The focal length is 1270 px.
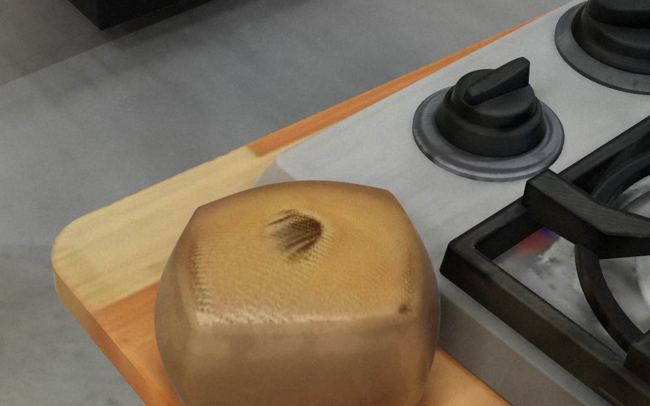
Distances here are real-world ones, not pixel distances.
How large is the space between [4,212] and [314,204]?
0.971m

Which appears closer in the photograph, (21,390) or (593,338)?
(593,338)

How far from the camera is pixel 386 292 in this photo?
1.039 ft

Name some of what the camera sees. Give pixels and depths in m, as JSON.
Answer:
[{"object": "stove knob", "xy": [483, 105], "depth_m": 0.407}, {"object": "brown rounded block", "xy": [362, 286], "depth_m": 0.316}]

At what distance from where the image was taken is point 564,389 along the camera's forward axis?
0.342 metres

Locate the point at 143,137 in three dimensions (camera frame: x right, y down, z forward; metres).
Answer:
(-0.193, -0.070, 1.353)

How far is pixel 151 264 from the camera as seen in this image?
393mm

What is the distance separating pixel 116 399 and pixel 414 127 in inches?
28.46

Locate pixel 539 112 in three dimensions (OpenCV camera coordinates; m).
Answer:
(0.070, -0.030, 0.415)

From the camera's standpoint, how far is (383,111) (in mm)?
430

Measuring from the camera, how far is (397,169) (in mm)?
408

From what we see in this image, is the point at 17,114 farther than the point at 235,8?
No

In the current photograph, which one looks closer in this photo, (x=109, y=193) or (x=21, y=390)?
(x=21, y=390)

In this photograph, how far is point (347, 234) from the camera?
0.328 m

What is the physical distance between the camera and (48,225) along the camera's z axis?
1.245m

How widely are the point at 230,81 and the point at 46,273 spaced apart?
34.9cm

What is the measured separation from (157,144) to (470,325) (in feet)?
3.322

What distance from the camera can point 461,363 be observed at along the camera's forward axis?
1.193 feet
